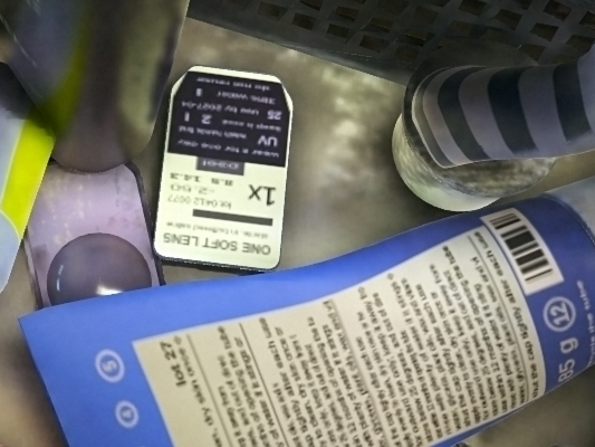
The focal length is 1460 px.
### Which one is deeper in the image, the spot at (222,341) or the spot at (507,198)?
the spot at (507,198)

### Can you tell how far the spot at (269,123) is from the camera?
about 13.4 inches

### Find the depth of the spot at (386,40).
about 13.5 inches

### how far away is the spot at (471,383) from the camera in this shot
about 12.2 inches

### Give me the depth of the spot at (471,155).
about 11.5 inches

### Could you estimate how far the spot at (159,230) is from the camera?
about 12.9 inches

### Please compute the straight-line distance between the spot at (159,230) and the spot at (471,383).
about 3.1 inches

